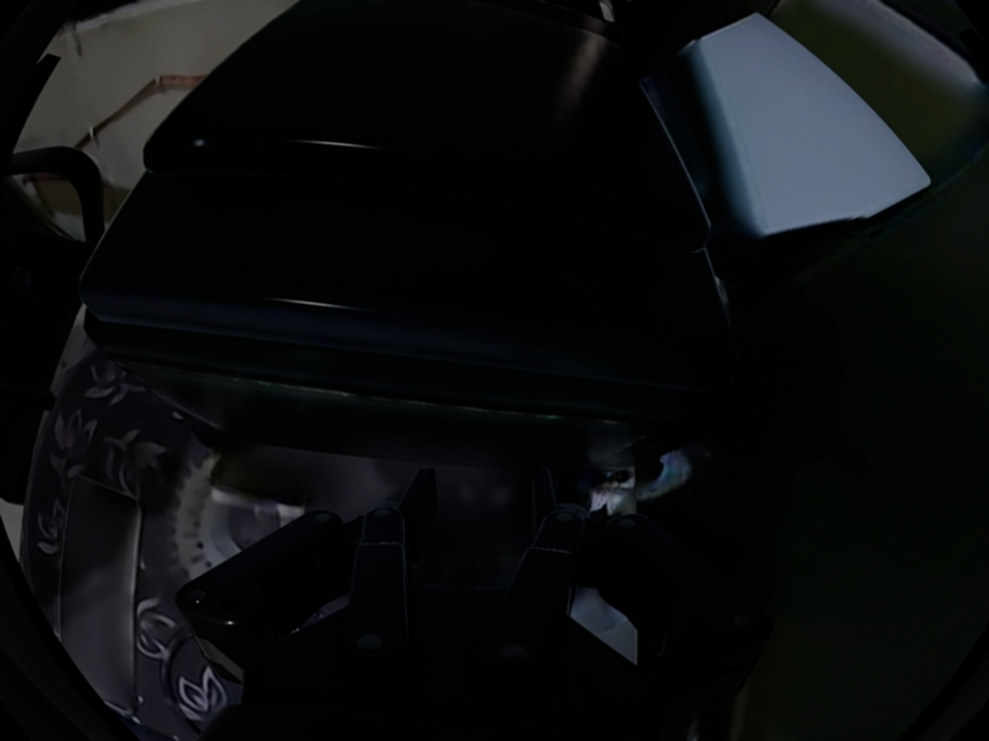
**Question:** How much approach distance remains between the fingertips and the spot at x=464, y=462? Measure in m. Roughly is fine. Reply in plain English.
**Answer:** The along-axis distance from the fingertips to the spot at x=464, y=462 works out to 0.08 metres.

**Question:** Is my end effector aligned on the spot at x=470, y=425 inside 0.051 metres? Write 1 for yes and 0 for no.
**Answer:** 1

**Question:** State whether the spot at x=810, y=98 appears left or right of the gripper. Reply in plain English.
**Answer:** In this image, the spot at x=810, y=98 sits on the gripper's right.

